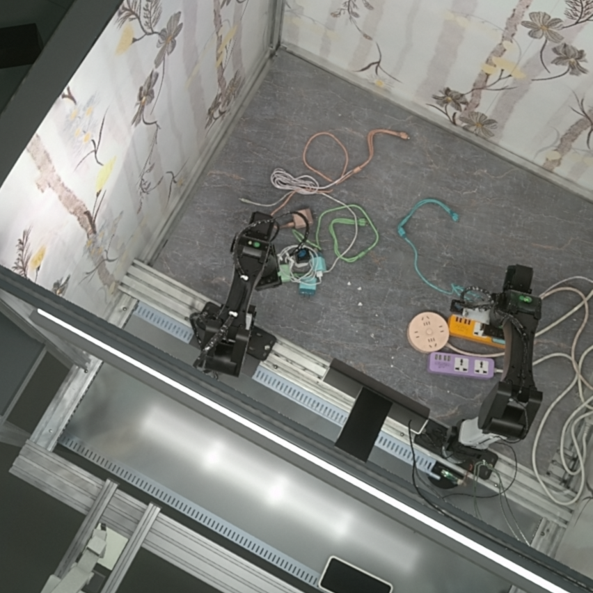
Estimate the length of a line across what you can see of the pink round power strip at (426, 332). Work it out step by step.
Physical span: about 10.2 cm
Edge pixels: (408, 339), (447, 326)
Span in pixels = sqrt((447 - 408)^2 + (339 - 326)^2) = 41 px
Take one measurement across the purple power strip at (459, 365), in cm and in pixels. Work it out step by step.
Physical span: about 17.6 cm
Edge pixels: (427, 361), (496, 370)
Span in pixels = sqrt((496 - 427)^2 + (370 - 361)^2) = 70 px
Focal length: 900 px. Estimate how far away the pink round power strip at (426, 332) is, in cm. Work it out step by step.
Distance from the camera = focal length * physical span / span in pixels = 900 * 10.2 / 41 = 223.9 cm
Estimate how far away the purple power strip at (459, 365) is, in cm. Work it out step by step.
Distance from the camera = focal length * physical span / span in pixels = 900 * 17.6 / 70 = 226.3 cm
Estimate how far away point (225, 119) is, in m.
2.441
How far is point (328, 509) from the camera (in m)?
2.167
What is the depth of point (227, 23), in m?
2.045
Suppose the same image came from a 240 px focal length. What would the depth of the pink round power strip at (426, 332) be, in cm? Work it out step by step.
Distance from the camera = focal length * physical span / span in pixels = 240 * 10.2 / 41 = 59.7 cm
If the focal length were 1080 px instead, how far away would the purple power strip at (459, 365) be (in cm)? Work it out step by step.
Distance from the camera = focal length * physical span / span in pixels = 1080 * 17.6 / 70 = 271.5 cm
